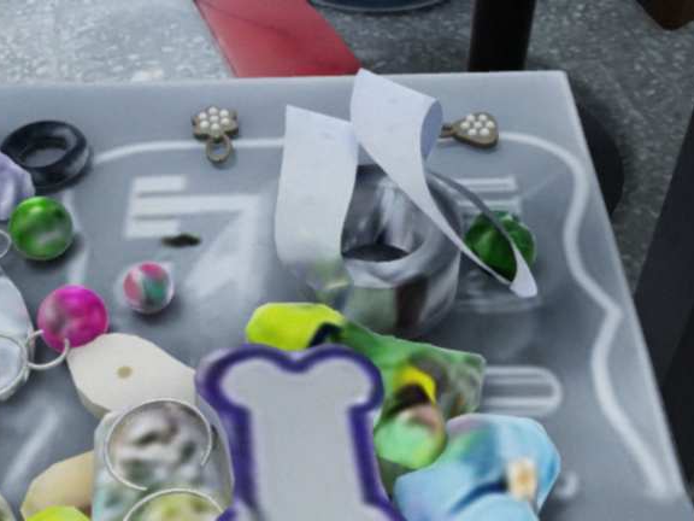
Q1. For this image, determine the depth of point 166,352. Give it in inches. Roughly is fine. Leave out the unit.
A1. 9

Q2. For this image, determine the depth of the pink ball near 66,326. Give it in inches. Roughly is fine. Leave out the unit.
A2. 9

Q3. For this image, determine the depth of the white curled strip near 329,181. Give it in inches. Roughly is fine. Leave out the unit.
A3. 9

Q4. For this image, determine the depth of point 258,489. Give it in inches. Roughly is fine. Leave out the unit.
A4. 7

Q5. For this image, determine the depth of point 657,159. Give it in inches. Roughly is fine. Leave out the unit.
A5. 33

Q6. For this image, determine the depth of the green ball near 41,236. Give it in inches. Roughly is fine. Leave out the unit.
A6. 10

